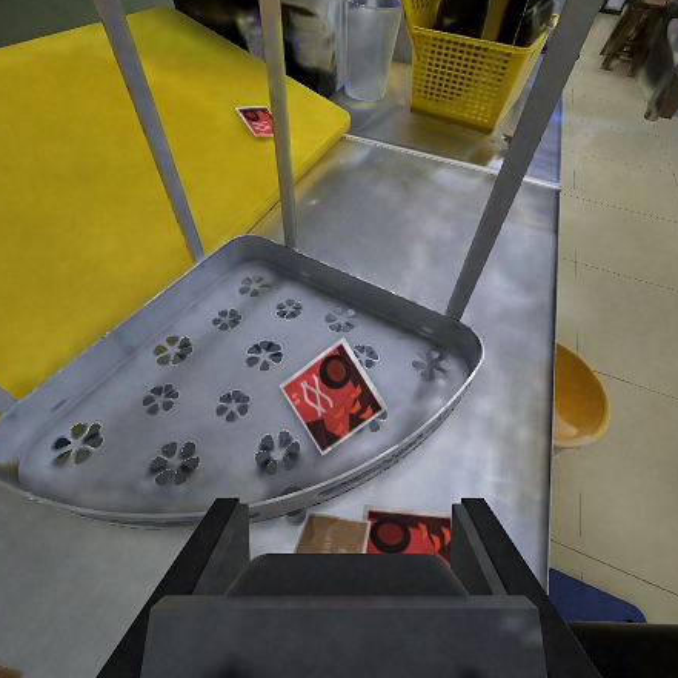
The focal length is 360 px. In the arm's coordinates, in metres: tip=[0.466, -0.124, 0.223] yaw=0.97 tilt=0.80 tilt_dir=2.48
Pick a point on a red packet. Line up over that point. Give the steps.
Red packet: pixel (339, 412)
Where the gripper would land: (336, 579)
Offset right in the picture ≈ -0.002 m
Offset up in the picture ≈ 0.087 m
Picture right, in the arm's axes = (cos(yaw), sin(yaw)) = (cos(0.97), sin(0.97)) = (0.565, 0.825)
Picture up, in the arm's axes = (-sin(yaw), cos(yaw)) = (-0.825, 0.565)
Move = offset right × picture right + offset up × picture up = -0.002 × (0.565, 0.825) + 0.087 × (-0.825, 0.565) = (-0.073, 0.048) m
Goal = tip + move = (0.466, -0.124) + (-0.073, 0.048) = (0.393, -0.076) m
Length of the move = √((-0.073)² + 0.048²) = 0.087 m
Lined up to begin with (within 0.02 m)? 0.087 ≥ 0.02, so no
